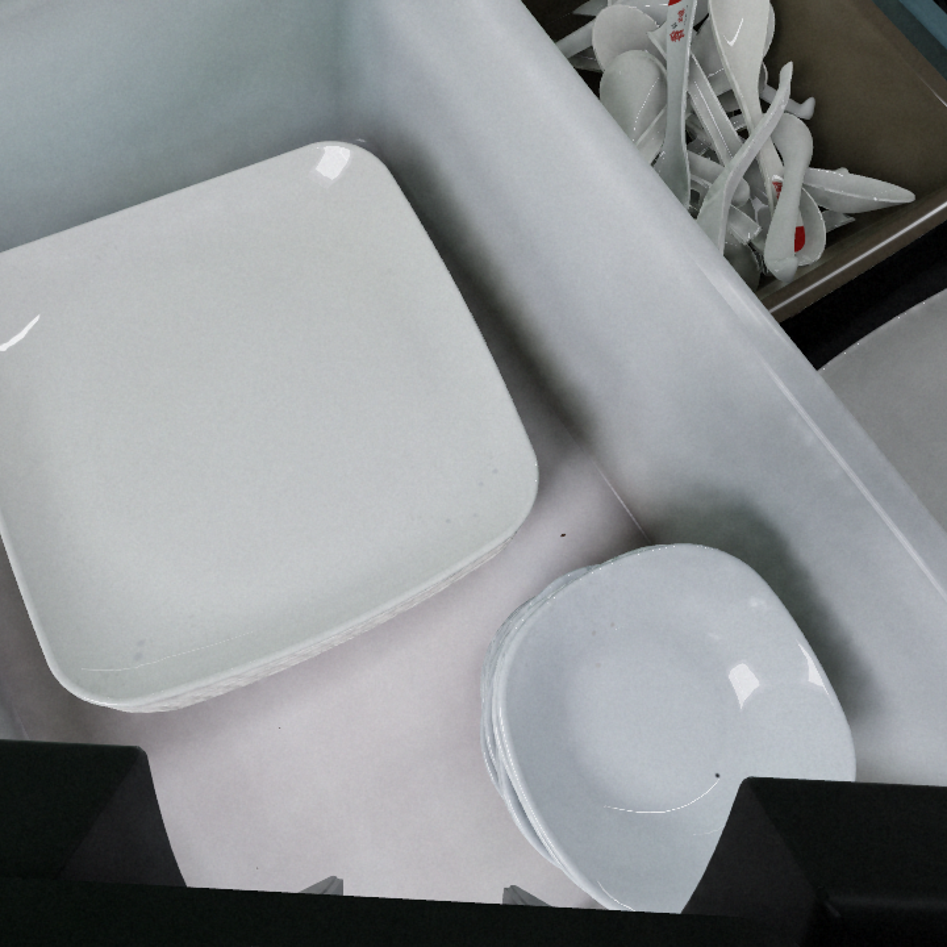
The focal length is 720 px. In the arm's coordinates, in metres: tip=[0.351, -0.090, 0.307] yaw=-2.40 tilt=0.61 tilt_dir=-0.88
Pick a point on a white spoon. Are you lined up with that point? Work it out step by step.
White spoon: at (724, 194)
Spot straight below the gripper: (406, 763)
Error right in the image ≈ 0.140 m
Error up in the image ≈ 0.280 m
Image right, in the arm's axes = (cos(yaw), sin(yaw)) = (cos(-2.40), sin(-2.40)) = (-0.737, -0.675)
Image up, in the arm's axes = (-sin(yaw), cos(yaw)) = (0.675, -0.737)
Move = error right × image right + error up × image up = 0.140 × (-0.737, -0.675) + 0.280 × (0.675, -0.737) = (0.086, -0.301) m
Goal = tip + move = (0.351, -0.090) + (0.086, -0.301) = (0.437, -0.391) m
Distance to move = √(0.086² + (-0.301)²) = 0.313 m
Lined up (within 0.02 m)? 0.313 ≥ 0.02, so no
